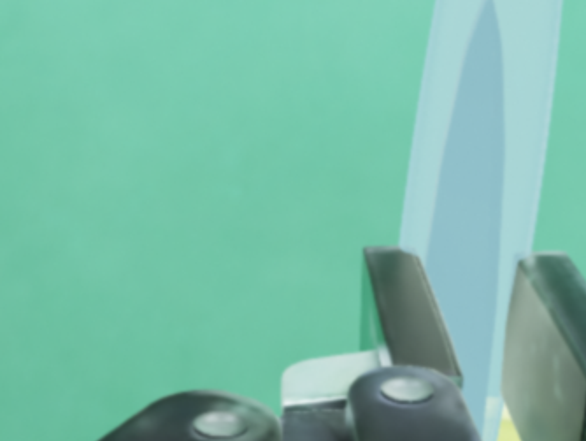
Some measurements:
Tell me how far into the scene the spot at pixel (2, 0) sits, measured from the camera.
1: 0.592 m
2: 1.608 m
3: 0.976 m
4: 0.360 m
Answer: 4
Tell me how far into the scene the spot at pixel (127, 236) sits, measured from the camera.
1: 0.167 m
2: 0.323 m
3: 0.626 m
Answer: 2
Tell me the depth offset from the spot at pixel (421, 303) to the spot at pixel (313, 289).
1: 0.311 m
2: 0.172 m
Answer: 2
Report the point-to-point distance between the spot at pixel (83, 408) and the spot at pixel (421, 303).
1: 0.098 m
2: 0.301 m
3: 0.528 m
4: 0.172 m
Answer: 4
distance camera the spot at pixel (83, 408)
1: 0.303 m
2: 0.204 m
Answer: 1
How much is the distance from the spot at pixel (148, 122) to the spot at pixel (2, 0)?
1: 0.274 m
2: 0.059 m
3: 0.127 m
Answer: 2
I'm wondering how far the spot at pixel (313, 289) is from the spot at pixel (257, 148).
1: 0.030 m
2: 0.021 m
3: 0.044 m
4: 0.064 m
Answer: 3
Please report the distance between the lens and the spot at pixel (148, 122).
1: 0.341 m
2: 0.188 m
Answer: 1
